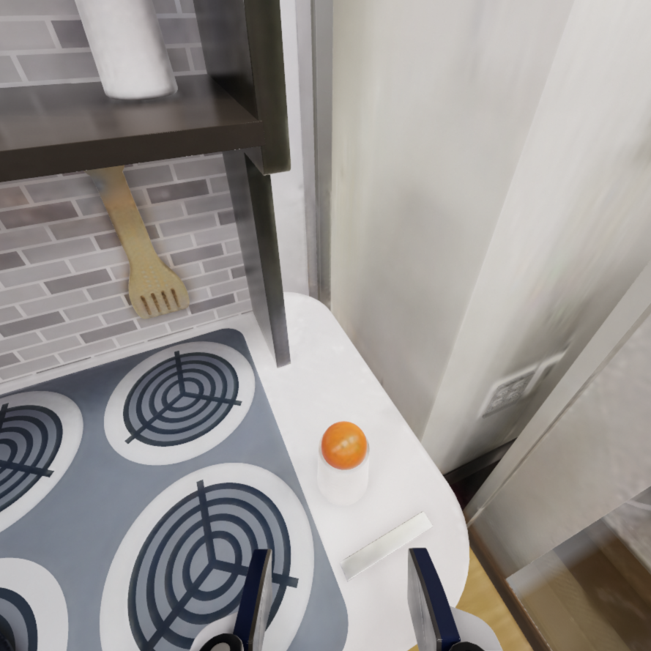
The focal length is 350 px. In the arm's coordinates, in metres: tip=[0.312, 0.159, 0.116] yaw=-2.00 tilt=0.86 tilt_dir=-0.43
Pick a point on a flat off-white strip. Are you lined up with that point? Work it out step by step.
Flat off-white strip: pixel (405, 530)
Spot straight below the gripper: (338, 604)
Gap right in the picture: about 0.041 m
Gap up in the picture: about 0.034 m
Picture right, in the arm's axes = (cos(yaw), sin(yaw)) = (cos(-2.00), sin(-2.00)) = (-0.416, -0.909)
Picture up, in the arm's axes = (-sin(yaw), cos(yaw)) = (0.909, -0.416)
Move = gap right * picture right + gap up * picture up = 0.041 * (-0.416, -0.909) + 0.034 * (0.909, -0.416) = (0.014, -0.051) m
Target = tip + move = (0.312, 0.159) + (0.014, -0.051) = (0.326, 0.108) m
Distance to move = sqrt(0.014^2 + (-0.051)^2) = 0.053 m
Lined up (within 0.02 m)? 0.053 >= 0.02, so no
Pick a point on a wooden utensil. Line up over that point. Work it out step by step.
Wooden utensil: pixel (159, 298)
Spot straight below the gripper: (338, 604)
Gap right in the picture: about -0.153 m
Gap up in the picture: about 0.197 m
Picture right, in the arm's axes = (cos(yaw), sin(yaw)) = (cos(-2.00), sin(-2.00)) = (-0.416, -0.909)
Picture up, in the arm's axes = (-sin(yaw), cos(yaw)) = (0.909, -0.416)
Move = gap right * picture right + gap up * picture up = -0.153 * (-0.416, -0.909) + 0.197 * (0.909, -0.416) = (0.243, 0.057) m
Target = tip + move = (0.312, 0.159) + (0.243, 0.057) = (0.555, 0.216) m
Distance to move = sqrt(0.243^2 + 0.057^2) = 0.250 m
Lined up before moving (within 0.02 m)? 0.250 >= 0.02, so no
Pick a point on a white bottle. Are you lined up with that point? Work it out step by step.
White bottle: pixel (127, 72)
Spot straight below the gripper: (338, 604)
Gap right in the picture: about -0.097 m
Gap up in the picture: about 0.157 m
Picture right, in the arm's axes = (cos(yaw), sin(yaw)) = (cos(-2.00), sin(-2.00)) = (-0.416, -0.909)
Picture up, in the arm's axes = (-sin(yaw), cos(yaw)) = (0.909, -0.416)
Move = gap right * picture right + gap up * picture up = -0.097 * (-0.416, -0.909) + 0.157 * (0.909, -0.416) = (0.183, 0.023) m
Target = tip + move = (0.312, 0.159) + (0.183, 0.023) = (0.495, 0.182) m
Distance to move = sqrt(0.183^2 + 0.023^2) = 0.184 m
Lined up (within 0.02 m)? 0.184 >= 0.02, so no
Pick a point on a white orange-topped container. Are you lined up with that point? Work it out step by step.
White orange-topped container: pixel (346, 447)
Spot straight below the gripper: (338, 604)
Gap right in the picture: about 0.005 m
Gap up in the picture: about 0.059 m
Picture right, in the arm's axes = (cos(yaw), sin(yaw)) = (cos(-2.00), sin(-2.00)) = (-0.416, -0.909)
Picture up, in the arm's axes = (-sin(yaw), cos(yaw)) = (0.909, -0.416)
Move = gap right * picture right + gap up * picture up = 0.005 * (-0.416, -0.909) + 0.059 * (0.909, -0.416) = (0.052, -0.029) m
Target = tip + move = (0.312, 0.159) + (0.052, -0.029) = (0.364, 0.130) m
Distance to move = sqrt(0.052^2 + (-0.029)^2) = 0.060 m
Lined up (within 0.02 m)? 0.060 >= 0.02, so no
